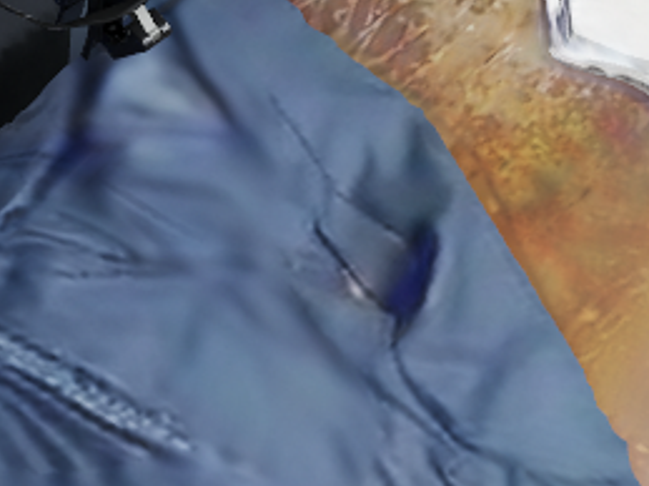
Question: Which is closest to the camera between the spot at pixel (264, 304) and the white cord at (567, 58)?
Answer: the spot at pixel (264, 304)

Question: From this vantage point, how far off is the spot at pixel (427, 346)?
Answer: 1.22 metres

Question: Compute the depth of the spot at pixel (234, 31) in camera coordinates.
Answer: 1.35 metres

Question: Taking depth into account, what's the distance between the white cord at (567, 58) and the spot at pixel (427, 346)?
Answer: 0.33 metres

